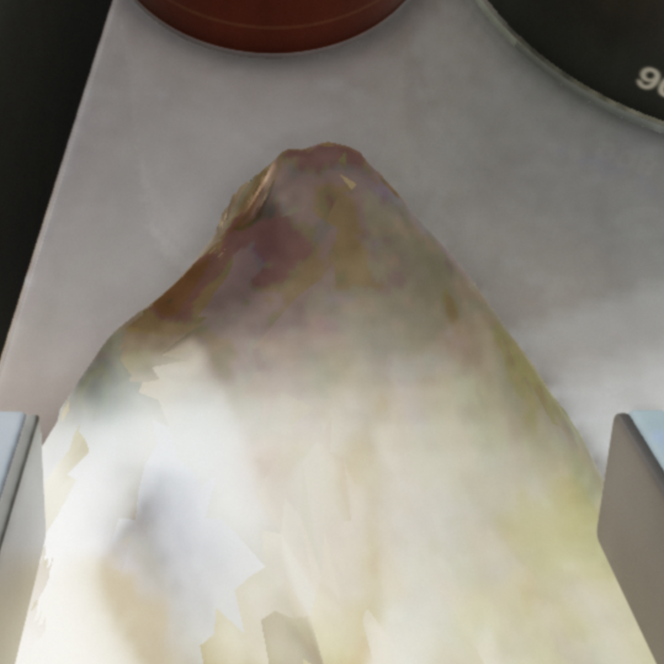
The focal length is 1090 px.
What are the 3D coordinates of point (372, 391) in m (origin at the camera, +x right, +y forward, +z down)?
(0.006, 0.177, 0.009)

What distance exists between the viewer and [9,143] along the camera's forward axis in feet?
0.855

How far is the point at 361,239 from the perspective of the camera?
0.190m

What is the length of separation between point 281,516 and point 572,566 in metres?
0.051

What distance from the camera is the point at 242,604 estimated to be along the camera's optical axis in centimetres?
15.9

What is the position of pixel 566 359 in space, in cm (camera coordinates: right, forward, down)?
(5.1, 24.5, 0.6)

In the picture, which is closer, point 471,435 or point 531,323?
point 471,435

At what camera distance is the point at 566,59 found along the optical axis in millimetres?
268

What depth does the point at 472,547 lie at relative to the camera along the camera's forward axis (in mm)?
175

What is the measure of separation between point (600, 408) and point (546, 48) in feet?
0.298

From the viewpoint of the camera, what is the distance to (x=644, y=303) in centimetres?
25.2

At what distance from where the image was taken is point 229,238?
0.639 ft

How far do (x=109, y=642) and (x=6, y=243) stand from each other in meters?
0.140

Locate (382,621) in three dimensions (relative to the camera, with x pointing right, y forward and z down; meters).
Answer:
(0.007, 0.161, 0.041)

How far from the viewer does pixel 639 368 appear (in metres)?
0.246

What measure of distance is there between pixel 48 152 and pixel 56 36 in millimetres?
32

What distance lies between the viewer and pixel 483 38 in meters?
0.278

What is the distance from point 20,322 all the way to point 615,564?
141mm

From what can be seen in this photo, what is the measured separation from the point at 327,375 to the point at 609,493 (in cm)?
4.7
